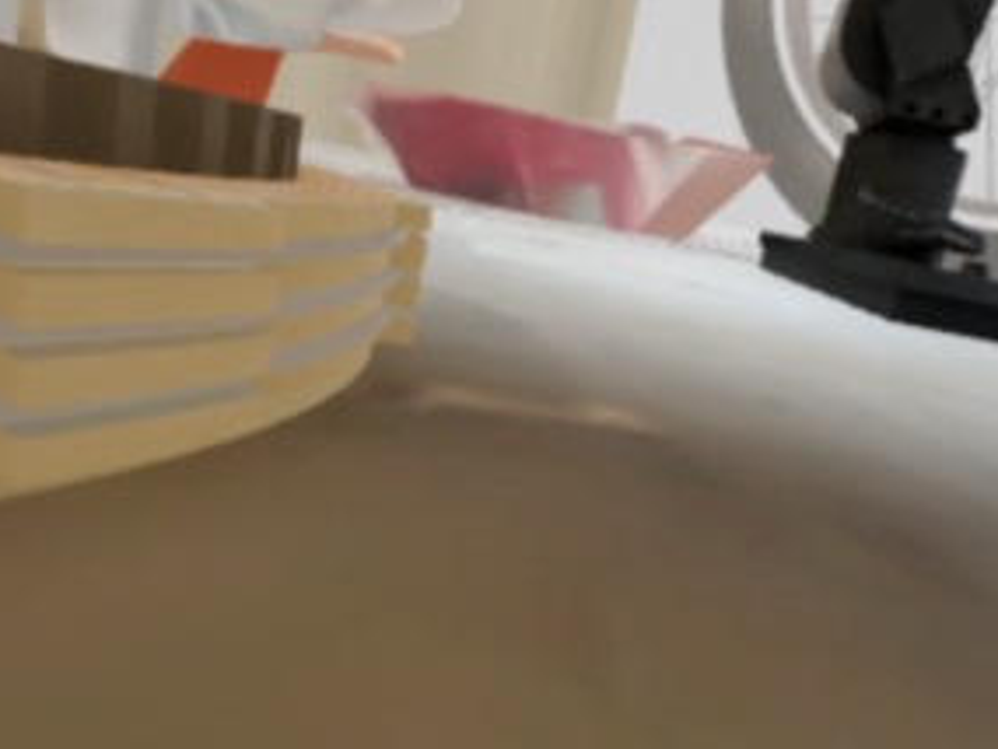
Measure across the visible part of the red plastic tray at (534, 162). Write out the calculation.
Real span ≈ 29.8 cm
Edge pixels: (371, 134), (734, 194)
Apparent span = √((734 − 371)² + (194 − 134)²) = 368 px
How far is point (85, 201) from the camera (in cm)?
3.7
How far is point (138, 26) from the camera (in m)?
0.086
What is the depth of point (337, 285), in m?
0.065
